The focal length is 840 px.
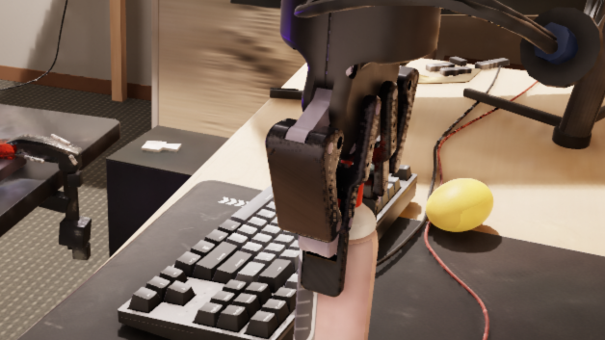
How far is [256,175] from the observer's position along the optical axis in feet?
3.083

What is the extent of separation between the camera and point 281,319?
0.614 metres

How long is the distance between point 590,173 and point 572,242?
0.651 feet

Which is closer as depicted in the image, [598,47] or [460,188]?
[598,47]

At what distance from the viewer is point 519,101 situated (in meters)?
1.258

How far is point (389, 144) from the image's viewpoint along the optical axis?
431 millimetres

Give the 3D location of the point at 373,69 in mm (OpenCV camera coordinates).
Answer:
(34, -48, 401)

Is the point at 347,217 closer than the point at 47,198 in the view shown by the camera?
Yes

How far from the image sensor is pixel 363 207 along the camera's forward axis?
1.434 feet

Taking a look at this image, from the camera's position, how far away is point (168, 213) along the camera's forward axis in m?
0.831

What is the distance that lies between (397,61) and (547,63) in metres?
0.092

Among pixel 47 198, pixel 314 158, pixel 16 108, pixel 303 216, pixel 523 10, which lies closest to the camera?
pixel 314 158

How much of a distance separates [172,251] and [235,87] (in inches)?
64.38

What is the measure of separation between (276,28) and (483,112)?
45.70 inches

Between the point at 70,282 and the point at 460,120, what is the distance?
4.381ft

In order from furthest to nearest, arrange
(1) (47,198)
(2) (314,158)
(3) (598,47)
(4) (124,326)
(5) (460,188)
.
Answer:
(1) (47,198), (5) (460,188), (4) (124,326), (2) (314,158), (3) (598,47)

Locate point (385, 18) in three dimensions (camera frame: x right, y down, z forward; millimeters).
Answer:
(36, -65, 363)

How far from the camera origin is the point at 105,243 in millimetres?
2358

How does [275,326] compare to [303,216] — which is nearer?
[303,216]

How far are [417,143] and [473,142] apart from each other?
0.077 m

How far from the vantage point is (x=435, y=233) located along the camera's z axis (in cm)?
82.8

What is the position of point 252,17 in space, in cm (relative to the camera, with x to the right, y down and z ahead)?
(-13.5, -41.3, 227.8)

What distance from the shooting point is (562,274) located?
76.7 centimetres
